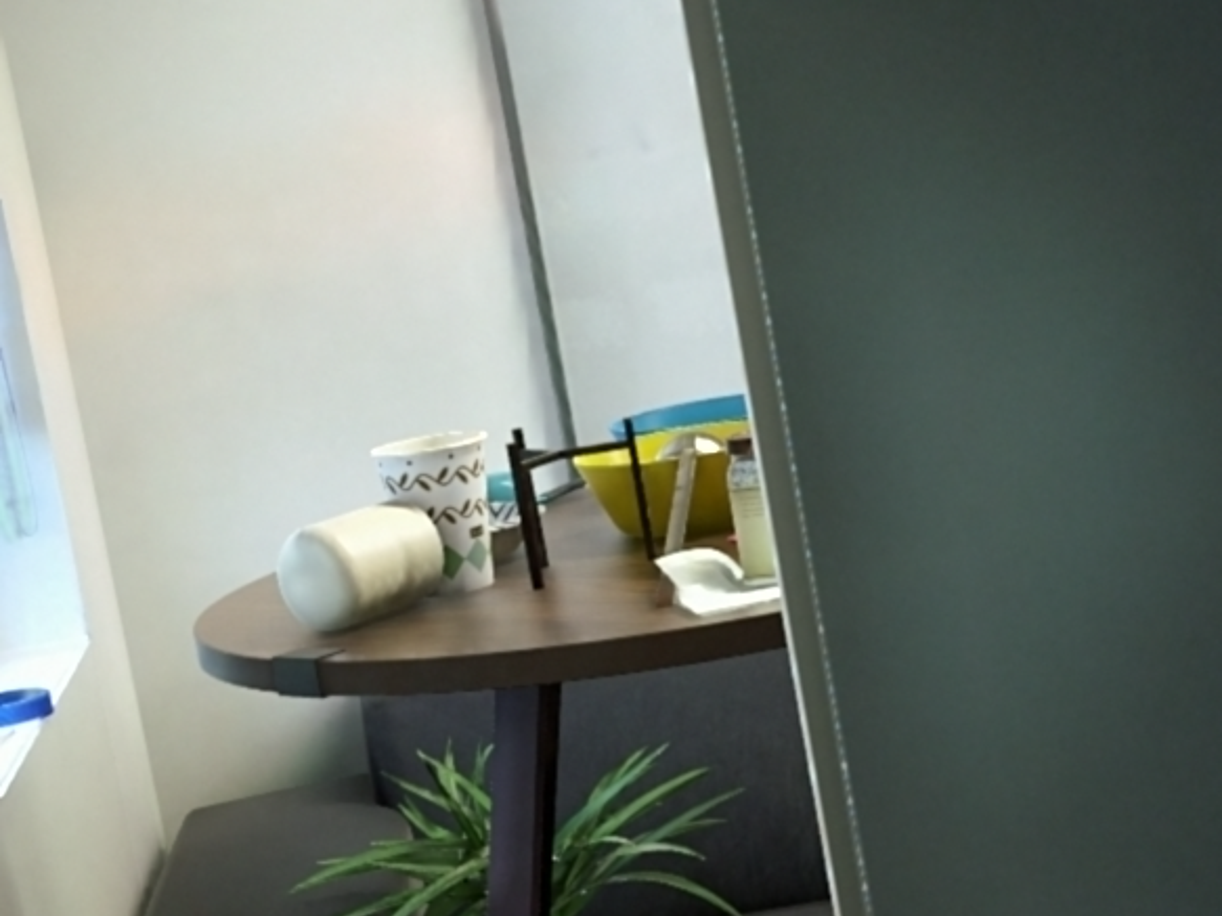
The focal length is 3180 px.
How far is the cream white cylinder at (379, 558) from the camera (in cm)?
234.2
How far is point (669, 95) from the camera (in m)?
3.923
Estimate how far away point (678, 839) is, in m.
3.743
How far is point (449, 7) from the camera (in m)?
3.909
